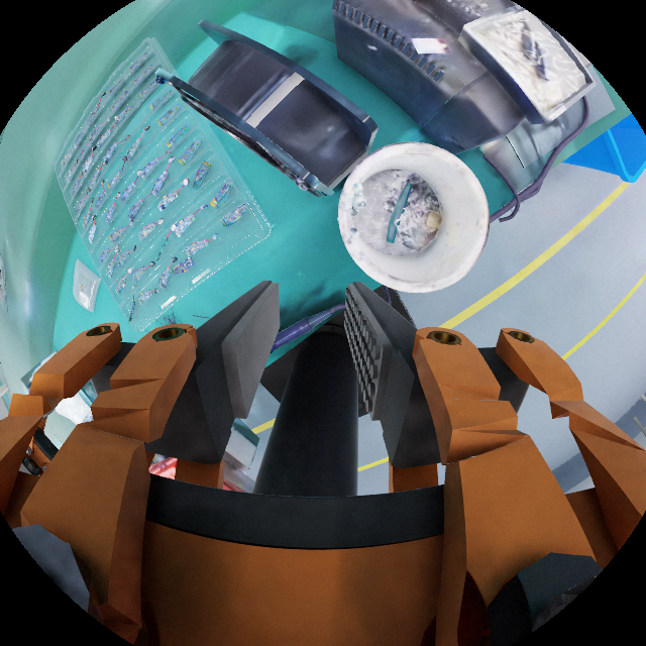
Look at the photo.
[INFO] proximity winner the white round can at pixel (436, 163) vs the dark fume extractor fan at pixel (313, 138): the dark fume extractor fan
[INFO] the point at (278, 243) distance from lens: 21.9 cm
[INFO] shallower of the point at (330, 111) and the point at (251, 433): the point at (330, 111)
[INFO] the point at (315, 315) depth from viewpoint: 23.6 cm
